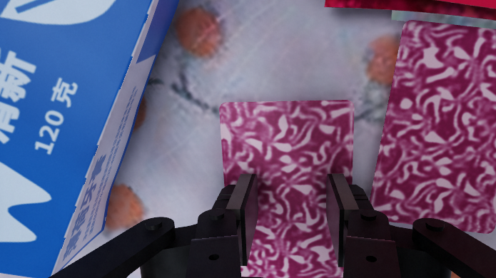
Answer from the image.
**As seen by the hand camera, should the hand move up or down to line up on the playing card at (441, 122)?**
up

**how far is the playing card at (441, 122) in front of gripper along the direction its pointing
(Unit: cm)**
0.7 centimeters

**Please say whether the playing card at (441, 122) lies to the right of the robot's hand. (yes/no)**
yes

